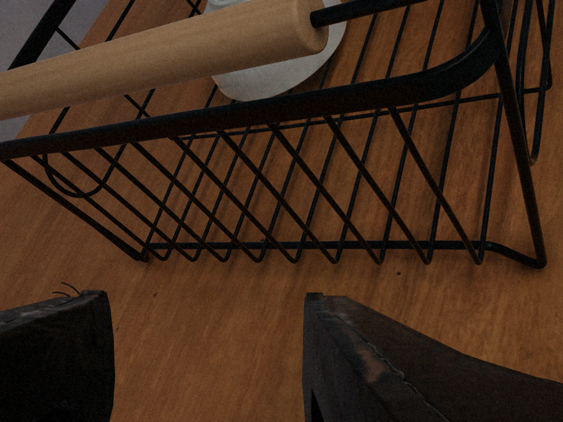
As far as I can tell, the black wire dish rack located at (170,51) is 19.0cm from the camera.
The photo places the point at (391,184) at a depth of 38.6cm.
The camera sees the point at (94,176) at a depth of 32.8cm.
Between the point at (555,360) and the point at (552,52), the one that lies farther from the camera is the point at (552,52).
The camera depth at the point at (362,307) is 6.4cm.
